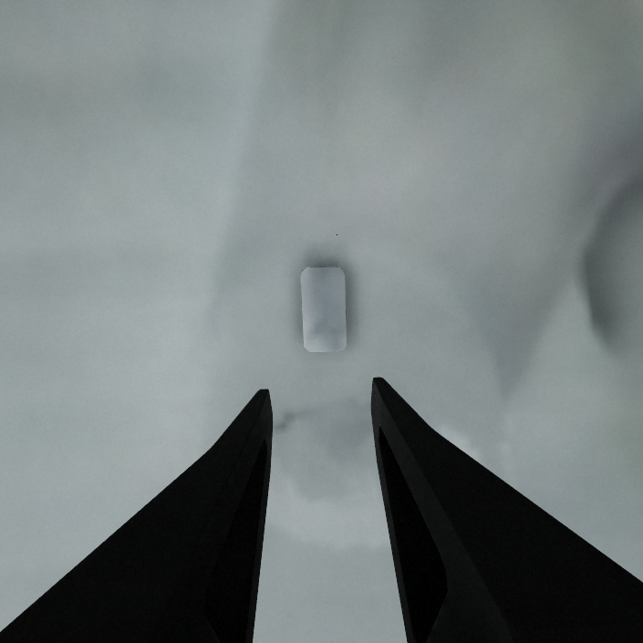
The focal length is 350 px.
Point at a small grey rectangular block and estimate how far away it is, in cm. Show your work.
Pixel: (326, 300)
Edge pixels: (322, 266), (324, 351)
Apparent size = √((324 − 322)² + (351 − 266)²) = 85 px
Actual size ≈ 3.8 cm
Depth = focal length × actual size ÷ apparent size = 350 × 3.8 ÷ 85 = 15.6 cm
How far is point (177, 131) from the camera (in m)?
0.146
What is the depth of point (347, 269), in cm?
15.7
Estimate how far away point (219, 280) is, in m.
0.155
